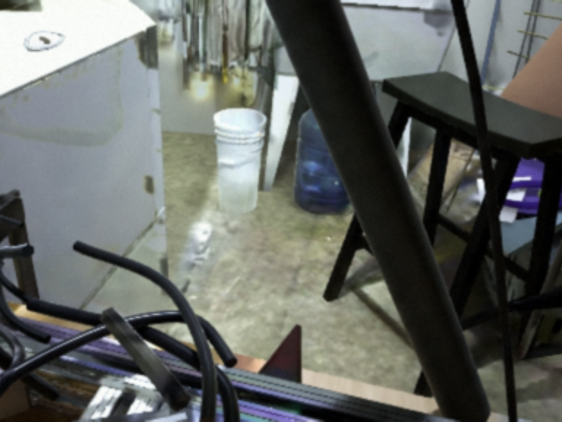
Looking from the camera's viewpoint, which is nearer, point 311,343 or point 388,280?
point 388,280

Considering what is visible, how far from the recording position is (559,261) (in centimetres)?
124.8

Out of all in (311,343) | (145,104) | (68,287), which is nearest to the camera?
(68,287)

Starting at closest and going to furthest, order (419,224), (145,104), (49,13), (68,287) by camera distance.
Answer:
1. (419,224)
2. (49,13)
3. (68,287)
4. (145,104)

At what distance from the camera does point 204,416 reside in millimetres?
231

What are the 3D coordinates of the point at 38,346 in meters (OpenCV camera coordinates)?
(-0.155, 0.087, 0.337)

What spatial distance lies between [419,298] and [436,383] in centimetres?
6.7

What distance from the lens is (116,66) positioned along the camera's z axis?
971 mm

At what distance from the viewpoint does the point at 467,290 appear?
50.85 inches

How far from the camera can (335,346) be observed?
60.72 inches

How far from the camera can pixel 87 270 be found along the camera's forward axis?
0.986 meters

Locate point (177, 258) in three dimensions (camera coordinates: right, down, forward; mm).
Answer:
(-357, 165, 1847)

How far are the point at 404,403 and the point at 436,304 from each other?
0.328ft

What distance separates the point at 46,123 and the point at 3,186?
0.409 ft

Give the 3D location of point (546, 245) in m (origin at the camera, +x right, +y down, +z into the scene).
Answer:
(0.658, 0.085, 1.381)

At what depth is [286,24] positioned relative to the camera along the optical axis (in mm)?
230

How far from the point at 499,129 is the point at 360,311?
731 mm

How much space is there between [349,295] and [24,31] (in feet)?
4.106

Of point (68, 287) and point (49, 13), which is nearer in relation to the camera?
point (49, 13)

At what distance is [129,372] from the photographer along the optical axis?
0.312 meters

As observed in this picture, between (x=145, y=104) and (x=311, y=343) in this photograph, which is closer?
(x=145, y=104)

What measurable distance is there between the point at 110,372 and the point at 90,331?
0.158ft

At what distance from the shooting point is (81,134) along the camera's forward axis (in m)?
0.889
